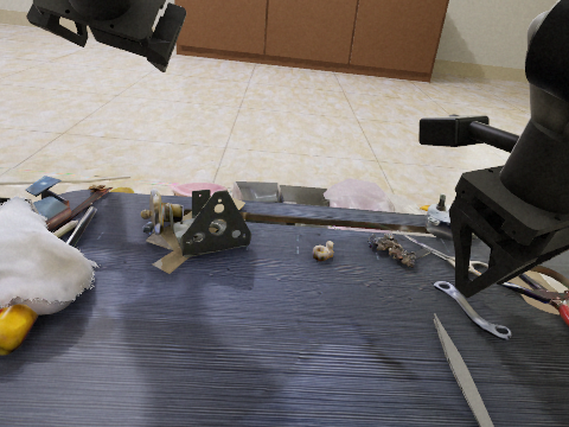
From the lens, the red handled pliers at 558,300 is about 38 centimeters away.
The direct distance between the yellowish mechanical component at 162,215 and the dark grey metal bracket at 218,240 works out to 7 centimeters.
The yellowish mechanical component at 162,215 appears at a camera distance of 43 centimeters.
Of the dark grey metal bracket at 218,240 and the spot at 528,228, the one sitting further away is the dark grey metal bracket at 218,240.
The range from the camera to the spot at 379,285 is 39 centimeters.
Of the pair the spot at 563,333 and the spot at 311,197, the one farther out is the spot at 311,197.
